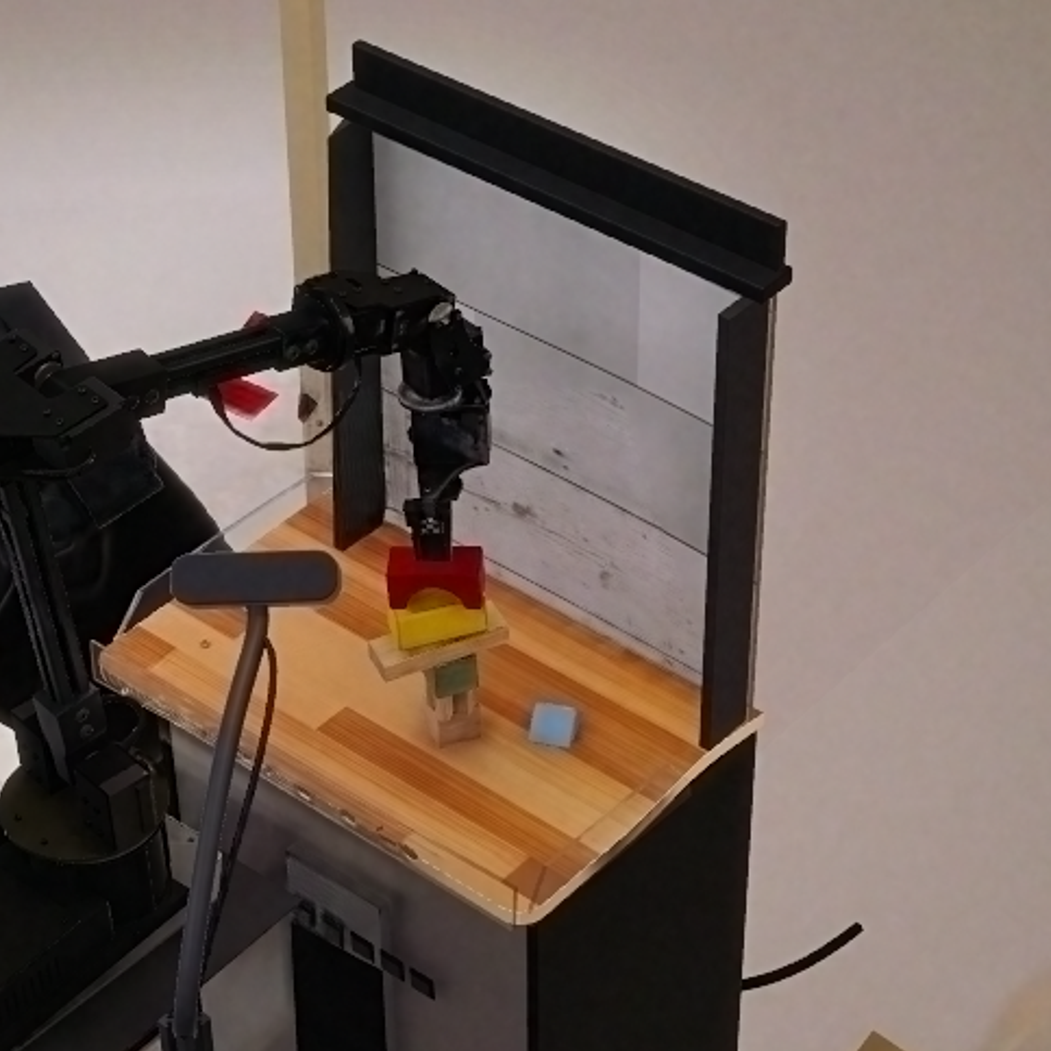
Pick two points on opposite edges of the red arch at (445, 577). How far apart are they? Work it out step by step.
Physical span ≈ 6.4 cm
Opposite edges: (385, 577), (484, 577)
Span in the image = 484 − 385 = 99 px
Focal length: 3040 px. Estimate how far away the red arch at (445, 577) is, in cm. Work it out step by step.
Depth = focal length × physical span / span in the image = 3040 × 6.4 / 99 = 196.5 cm
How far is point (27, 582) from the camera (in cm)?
172.7
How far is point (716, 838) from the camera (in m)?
2.107
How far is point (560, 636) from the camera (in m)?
2.141
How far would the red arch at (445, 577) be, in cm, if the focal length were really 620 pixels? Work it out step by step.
Depth = focal length × physical span / span in the image = 620 × 6.4 / 99 = 40.1 cm
